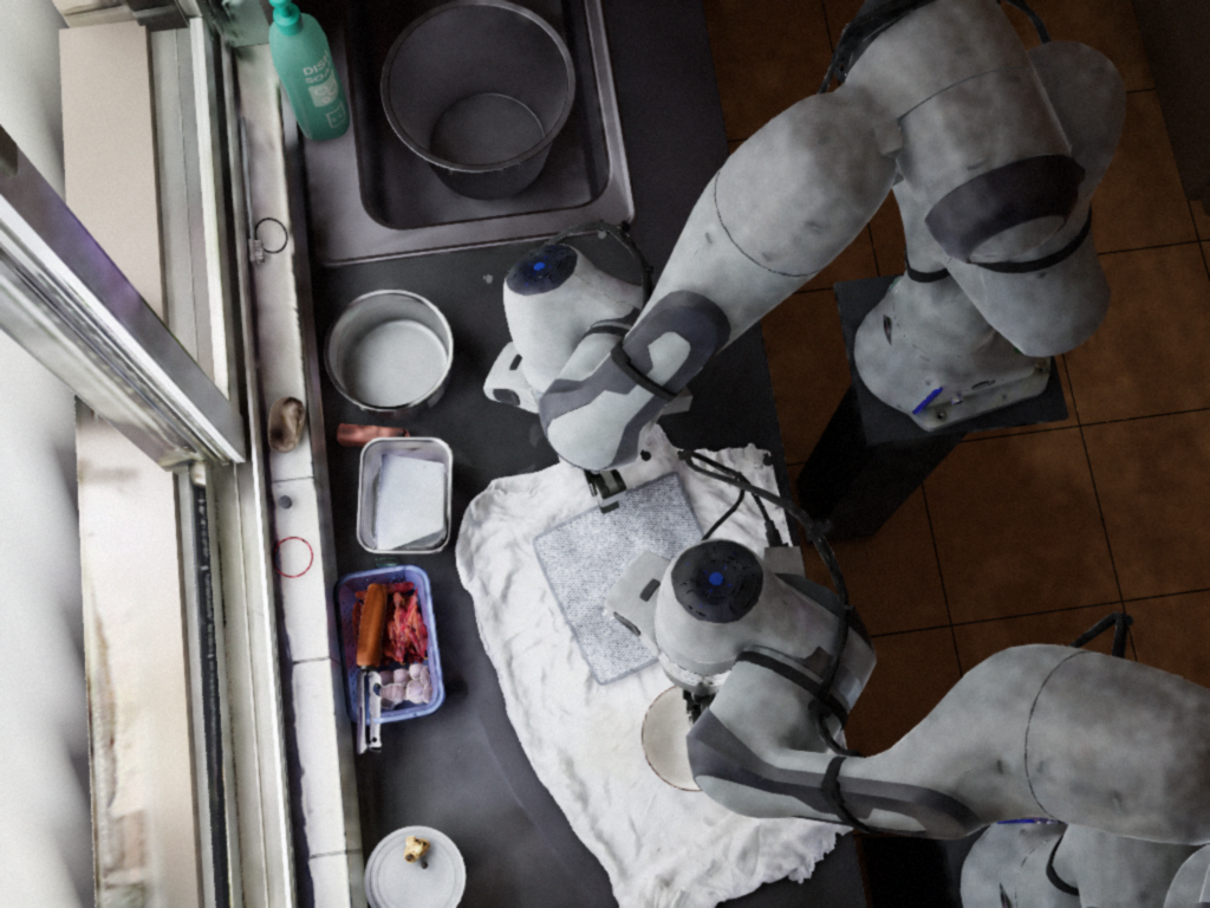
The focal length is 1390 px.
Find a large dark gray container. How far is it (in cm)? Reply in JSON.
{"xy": [440, 73], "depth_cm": 182.4}
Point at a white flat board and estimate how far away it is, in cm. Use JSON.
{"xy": [397, 513], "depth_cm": 150.6}
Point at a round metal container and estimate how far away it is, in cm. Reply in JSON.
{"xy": [379, 362], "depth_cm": 159.9}
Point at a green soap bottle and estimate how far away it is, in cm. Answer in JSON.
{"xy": [324, 110], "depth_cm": 160.4}
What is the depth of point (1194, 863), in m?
1.006
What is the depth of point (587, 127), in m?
1.861
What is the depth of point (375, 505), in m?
1.516
